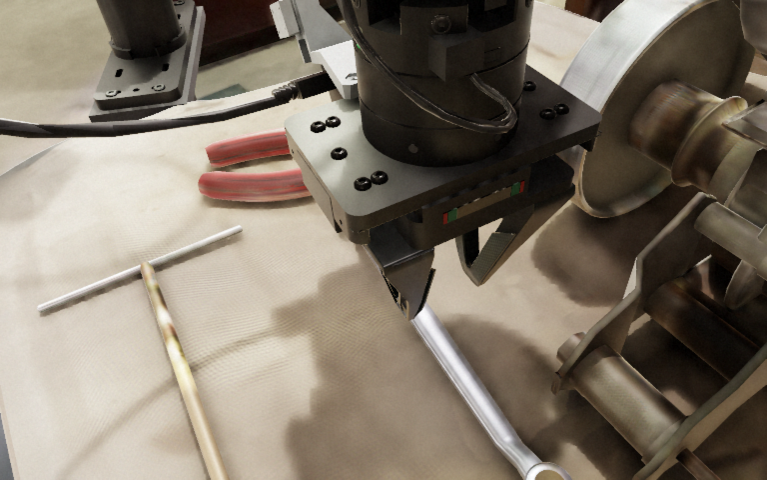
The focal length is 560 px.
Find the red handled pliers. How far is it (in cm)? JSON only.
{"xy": [283, 190], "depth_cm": 36.0}
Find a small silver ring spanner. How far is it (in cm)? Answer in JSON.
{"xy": [490, 416], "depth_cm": 24.7}
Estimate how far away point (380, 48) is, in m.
0.163
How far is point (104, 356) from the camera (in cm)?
28.8
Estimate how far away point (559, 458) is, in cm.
23.9
